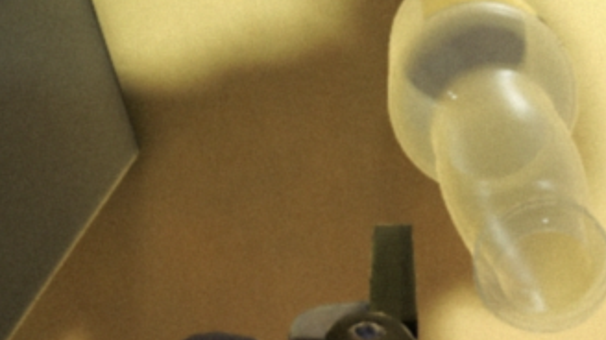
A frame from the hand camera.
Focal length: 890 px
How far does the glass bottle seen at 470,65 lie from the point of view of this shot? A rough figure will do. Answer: around 25 centimeters
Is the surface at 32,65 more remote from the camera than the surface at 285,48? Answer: no
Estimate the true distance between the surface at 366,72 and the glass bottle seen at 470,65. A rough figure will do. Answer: around 15 centimeters
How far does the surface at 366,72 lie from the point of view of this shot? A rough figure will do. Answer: around 40 centimeters
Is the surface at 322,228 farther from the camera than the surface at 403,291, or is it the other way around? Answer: the surface at 322,228
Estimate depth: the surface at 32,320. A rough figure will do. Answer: around 45 centimeters
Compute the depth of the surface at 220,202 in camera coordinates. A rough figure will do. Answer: around 42 centimeters
